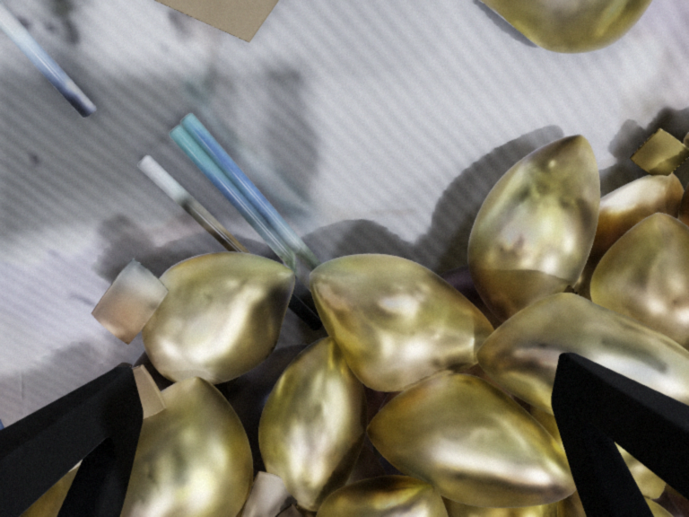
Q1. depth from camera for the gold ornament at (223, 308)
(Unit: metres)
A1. 0.238

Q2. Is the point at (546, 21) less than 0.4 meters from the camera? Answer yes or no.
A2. Yes

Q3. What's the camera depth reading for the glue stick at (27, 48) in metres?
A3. 0.218

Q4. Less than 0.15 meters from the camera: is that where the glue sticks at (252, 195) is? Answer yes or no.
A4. No

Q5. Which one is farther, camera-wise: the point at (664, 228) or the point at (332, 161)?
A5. point at (332, 161)

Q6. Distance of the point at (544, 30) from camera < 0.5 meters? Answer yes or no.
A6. Yes

